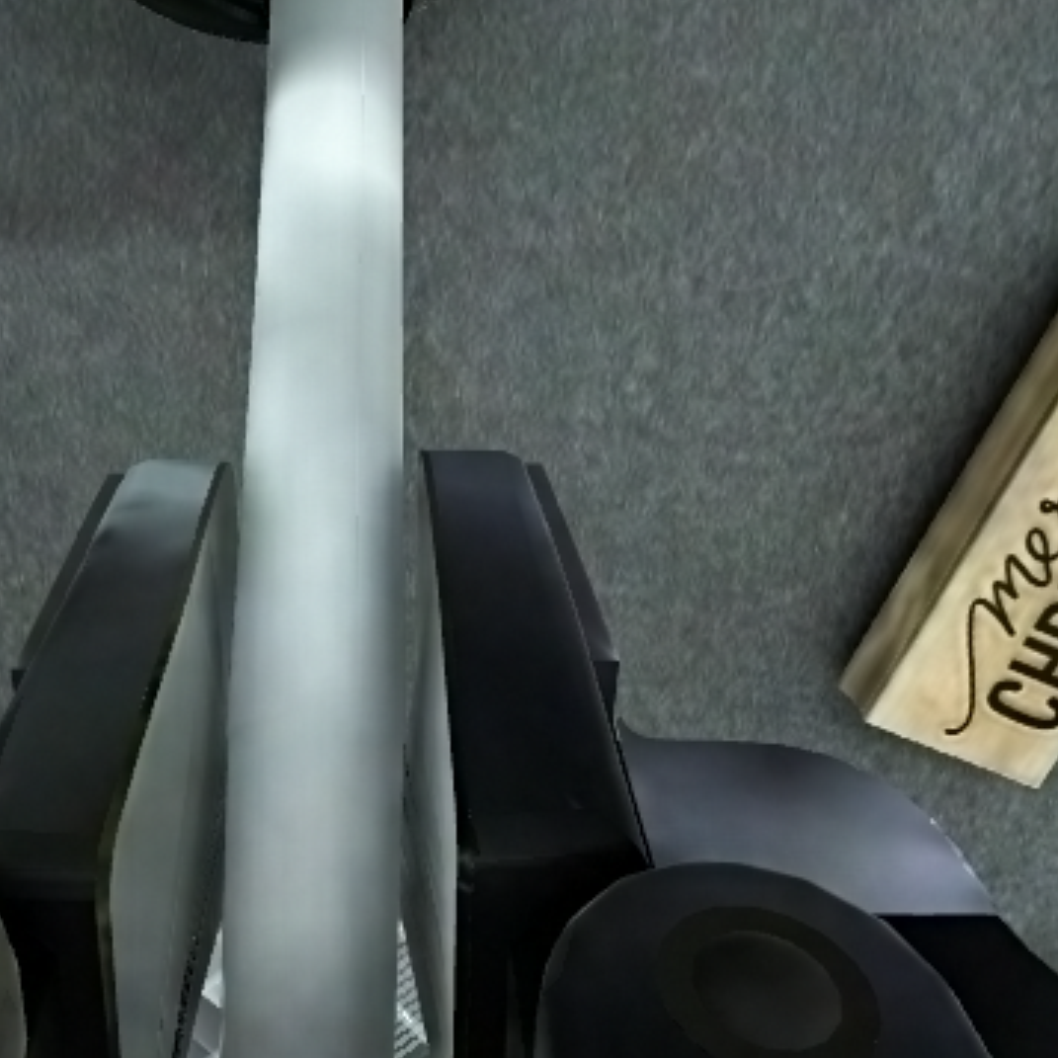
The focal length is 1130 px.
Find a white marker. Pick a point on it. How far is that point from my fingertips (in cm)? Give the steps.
Where the fingertips would meet: pixel (323, 602), depth: about 7.6 cm
White marker: pixel (342, 294), depth: about 7.7 cm
Ahead = object depth - fingertip depth = 7.7 - 7.6 = 0.1 cm
Right of the fingertips: about 0.1 cm
Down from the fingertips: about -2.1 cm
Distance = sqrt(ahead^2 + right^2 + down^2) = sqrt(0.1^2 + 0.1^2 + (-2.1)^2) = 2.1 cm
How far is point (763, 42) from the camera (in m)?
0.264
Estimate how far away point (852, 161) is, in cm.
27.1
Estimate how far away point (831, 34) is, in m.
0.263
